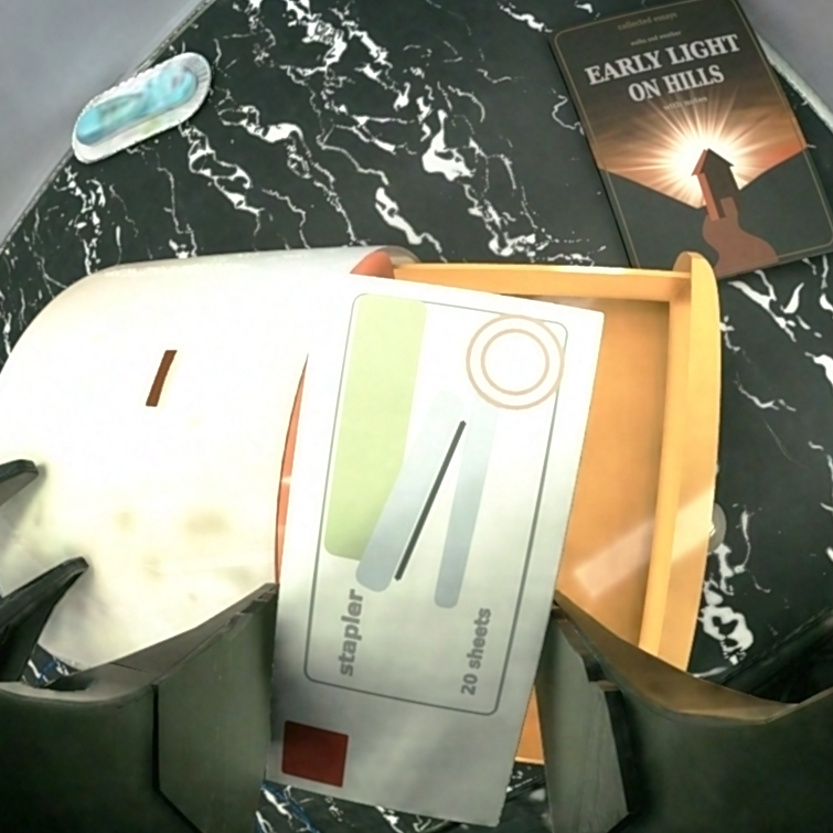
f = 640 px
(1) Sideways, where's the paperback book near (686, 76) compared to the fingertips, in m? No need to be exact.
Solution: 0.17 metres to the right.
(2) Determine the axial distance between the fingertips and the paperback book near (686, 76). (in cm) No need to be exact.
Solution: 35 centimetres.
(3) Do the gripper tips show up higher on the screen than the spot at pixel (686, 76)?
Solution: No.
